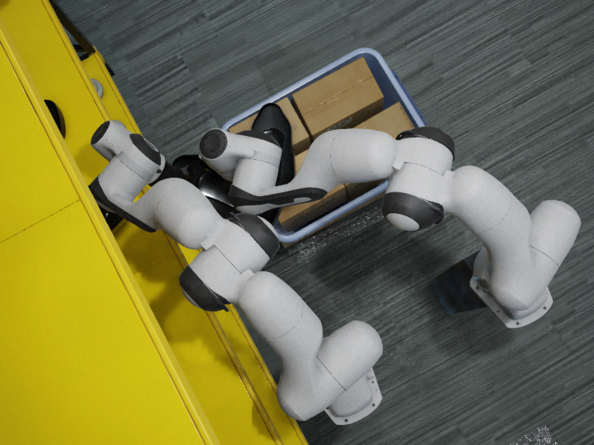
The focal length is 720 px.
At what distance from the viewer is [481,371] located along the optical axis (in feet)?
8.621

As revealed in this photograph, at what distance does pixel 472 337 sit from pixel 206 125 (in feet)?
4.268

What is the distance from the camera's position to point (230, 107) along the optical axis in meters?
2.850

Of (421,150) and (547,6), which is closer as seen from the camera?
(421,150)

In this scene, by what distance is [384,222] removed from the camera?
2.737m

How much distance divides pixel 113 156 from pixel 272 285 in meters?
0.569

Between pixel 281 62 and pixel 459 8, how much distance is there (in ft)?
2.414

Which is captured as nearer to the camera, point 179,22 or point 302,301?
point 302,301

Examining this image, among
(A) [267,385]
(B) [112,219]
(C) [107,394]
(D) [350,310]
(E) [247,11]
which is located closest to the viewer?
(C) [107,394]

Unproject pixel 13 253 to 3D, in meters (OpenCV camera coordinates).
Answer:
(-0.506, 0.054, 1.283)

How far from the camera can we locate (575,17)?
281.1 cm

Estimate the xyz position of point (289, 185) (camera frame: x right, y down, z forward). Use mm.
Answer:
(-15, -77, 1504)

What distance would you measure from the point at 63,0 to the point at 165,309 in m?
1.646

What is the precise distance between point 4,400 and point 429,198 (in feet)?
2.766

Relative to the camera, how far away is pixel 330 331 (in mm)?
2687

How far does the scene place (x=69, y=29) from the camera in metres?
2.474

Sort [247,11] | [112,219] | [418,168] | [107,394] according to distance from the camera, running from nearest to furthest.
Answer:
[107,394]
[418,168]
[112,219]
[247,11]

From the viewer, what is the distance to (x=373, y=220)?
273.8cm

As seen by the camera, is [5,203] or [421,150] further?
[421,150]

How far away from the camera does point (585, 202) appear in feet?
8.849

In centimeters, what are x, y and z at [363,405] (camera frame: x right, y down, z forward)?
(16.3, 45.1, 177.4)

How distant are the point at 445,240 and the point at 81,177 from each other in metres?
1.683

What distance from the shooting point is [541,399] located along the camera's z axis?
259.9 cm
